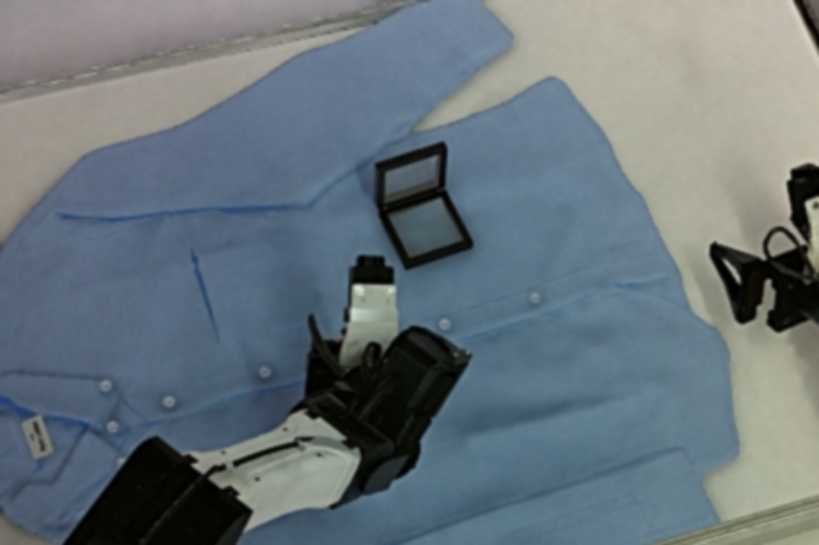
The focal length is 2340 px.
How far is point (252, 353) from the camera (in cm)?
215.2
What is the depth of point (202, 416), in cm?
210.9
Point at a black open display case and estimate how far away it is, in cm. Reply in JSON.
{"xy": [405, 191], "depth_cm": 222.6}
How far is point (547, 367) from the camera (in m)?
2.16
